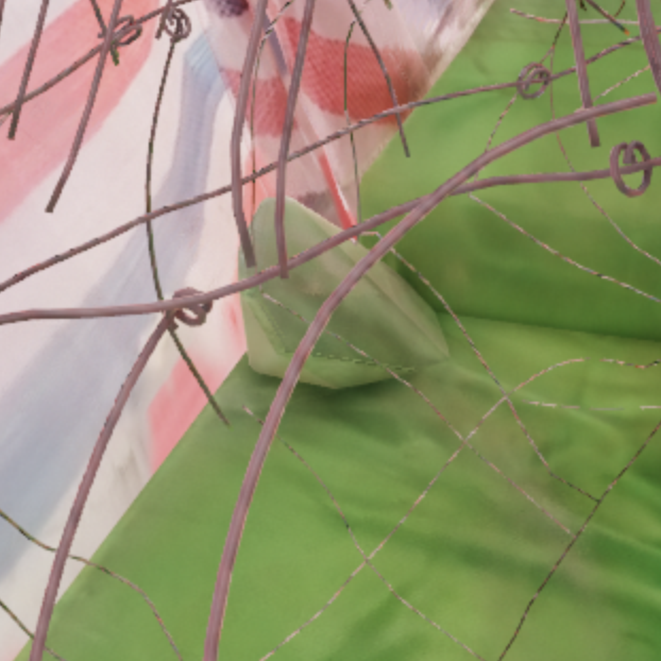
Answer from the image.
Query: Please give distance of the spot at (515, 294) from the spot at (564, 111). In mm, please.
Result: Around 127 millimeters.
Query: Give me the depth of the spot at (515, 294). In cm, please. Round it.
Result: Around 60 centimeters.
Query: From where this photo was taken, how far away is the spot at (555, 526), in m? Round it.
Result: Around 0.50 meters.
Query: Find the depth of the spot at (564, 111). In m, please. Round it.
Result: Around 0.66 meters.
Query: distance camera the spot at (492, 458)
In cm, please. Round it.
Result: Around 53 centimeters.
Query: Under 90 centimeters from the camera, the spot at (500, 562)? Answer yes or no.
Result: Yes.
